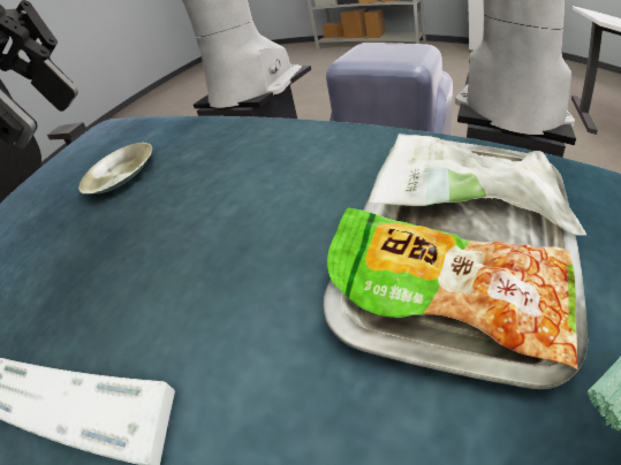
Q1. Does the white printed package at (407, 170) lie farther from the camera than the white folded laptop stand at (111, 405)? Reply YES or NO.
A1. YES

Q2. The silver plate at (111, 170) is how far from the camera? Give it in cm. Tell me briefly.
A2. Somewhere near 49.8 cm.

Q3. Is the surface at (341, 208) farther from the camera than the surface at (445, 174), or is it the other way around? Tell me briefly.
A3. Probably the surface at (341, 208).

Q4. Any idea how far the silver plate at (111, 170) is from the white folded laptop stand at (111, 405)? Give it in cm. Tell me briefly.
A4. Straight line: 43.1 cm.

Q5. From where the camera is, is the surface at (289, 352) the more distant one compared to the surface at (279, 128)? Reply YES or NO.
A5. NO

Q6. Say whether the surface at (360, 184) is located less than 18 cm from the camera that shot this. Reply YES or NO.
A6. NO

Q7. Report the depth value at the surface at (554, 54). Give it in cm. Tell me briefly.
A7. Looks like 30.1 cm.

Q8. Depth estimate for the surface at (398, 365), please. Give it in cm. Tell me briefly.
A8. The surface at (398, 365) sits about 20.3 cm away.

